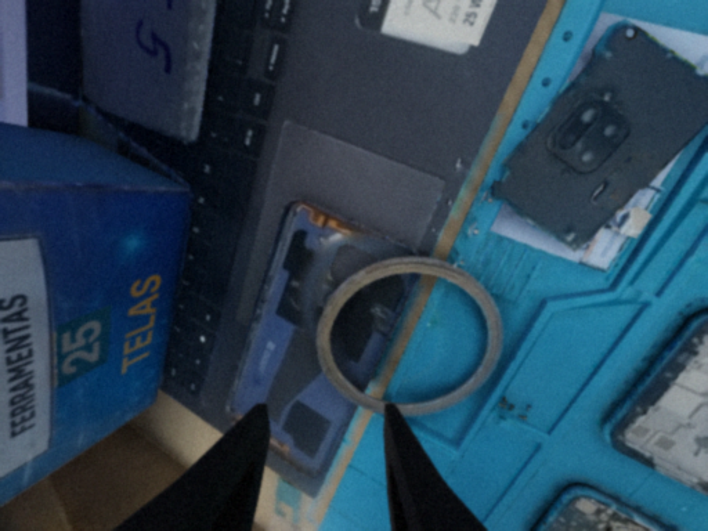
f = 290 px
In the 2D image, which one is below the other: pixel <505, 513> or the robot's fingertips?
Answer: pixel <505, 513>
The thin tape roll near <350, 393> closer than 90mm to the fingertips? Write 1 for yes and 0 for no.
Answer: 1
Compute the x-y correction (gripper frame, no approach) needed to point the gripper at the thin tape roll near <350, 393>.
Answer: 7mm to the right and 38mm down
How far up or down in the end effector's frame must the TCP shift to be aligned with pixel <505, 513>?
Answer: 108mm down
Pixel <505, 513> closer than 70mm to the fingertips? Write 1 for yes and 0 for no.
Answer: 0
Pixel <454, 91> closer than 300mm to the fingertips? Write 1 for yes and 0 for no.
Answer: 1
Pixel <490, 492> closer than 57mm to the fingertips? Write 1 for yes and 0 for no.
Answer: 0
